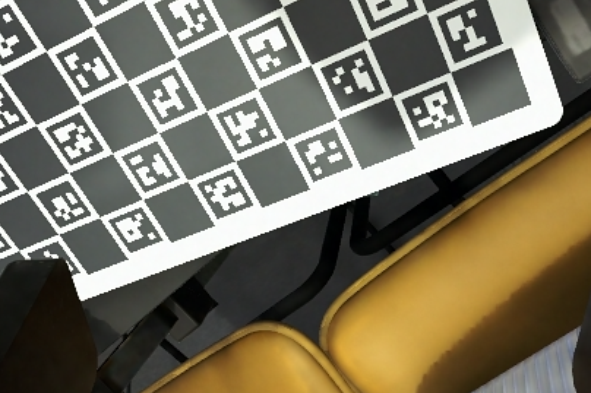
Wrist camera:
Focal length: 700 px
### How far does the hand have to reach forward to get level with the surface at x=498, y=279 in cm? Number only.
20.7

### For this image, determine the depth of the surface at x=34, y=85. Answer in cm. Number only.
24.0

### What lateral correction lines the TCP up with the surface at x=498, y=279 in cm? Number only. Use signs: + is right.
+8.6

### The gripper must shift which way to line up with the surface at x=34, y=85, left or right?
left

